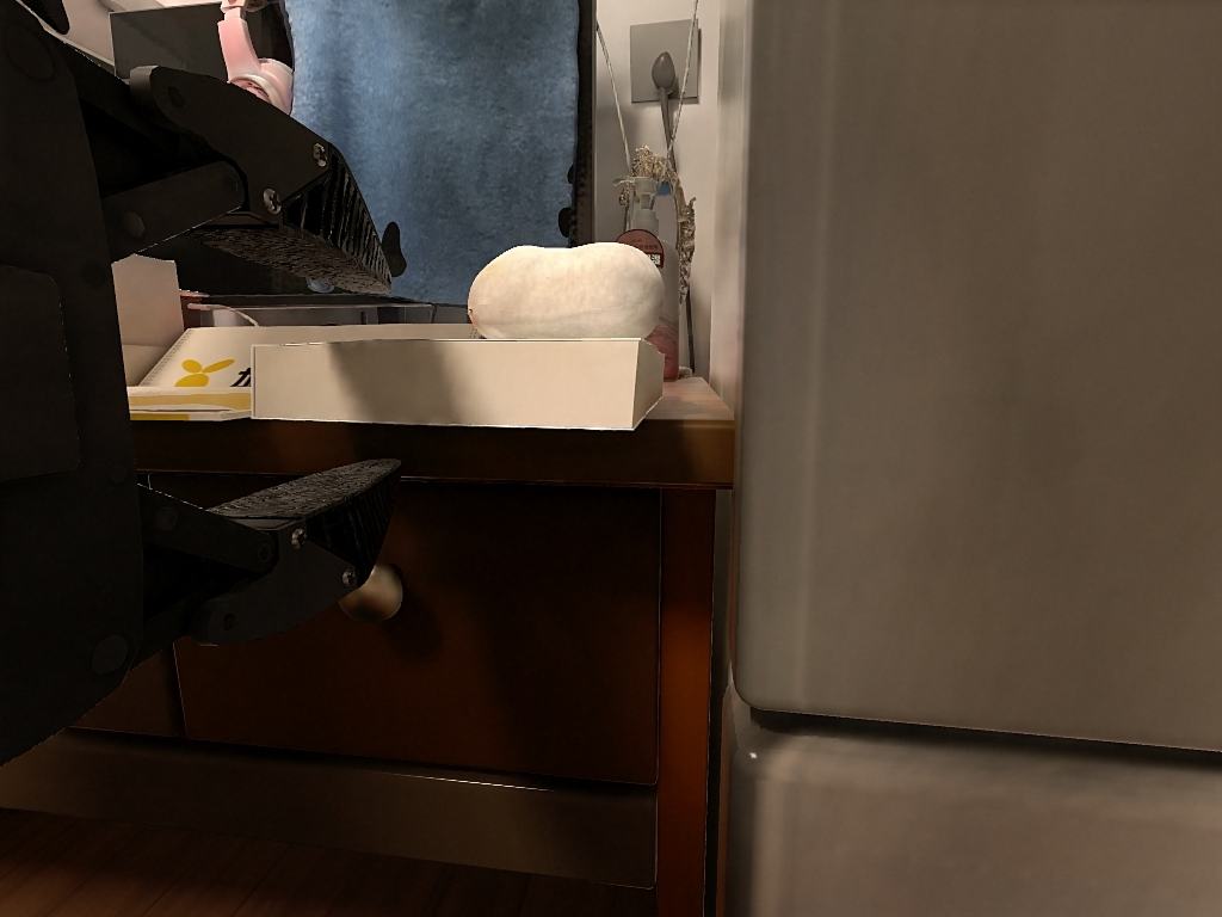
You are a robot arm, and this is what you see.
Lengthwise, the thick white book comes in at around 14 centimeters.
